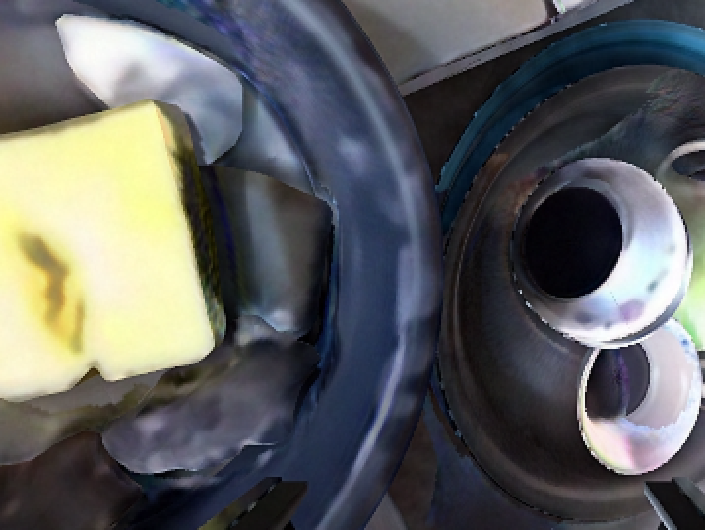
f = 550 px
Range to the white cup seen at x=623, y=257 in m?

0.441 meters

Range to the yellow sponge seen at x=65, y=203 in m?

0.204 meters

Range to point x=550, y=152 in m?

0.455 meters

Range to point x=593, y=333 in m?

0.421 meters

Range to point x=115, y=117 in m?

0.195 meters

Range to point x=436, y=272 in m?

0.178 meters

